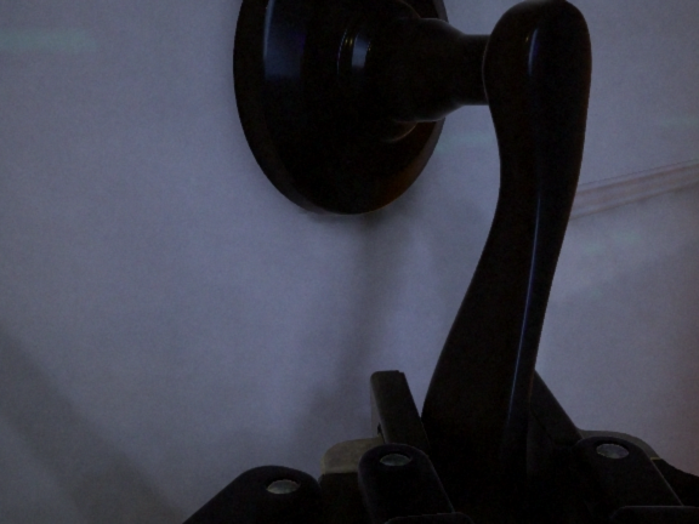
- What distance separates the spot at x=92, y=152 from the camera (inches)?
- 5.2 inches, roughly.
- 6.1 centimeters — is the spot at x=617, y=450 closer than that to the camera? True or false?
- False
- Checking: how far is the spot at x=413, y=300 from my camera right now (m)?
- That's 0.207 meters.
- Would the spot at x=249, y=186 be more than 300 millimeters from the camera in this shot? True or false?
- False
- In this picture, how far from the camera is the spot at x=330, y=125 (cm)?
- 15.7 centimeters from the camera.
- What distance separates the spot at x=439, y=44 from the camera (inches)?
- About 5.9 inches.
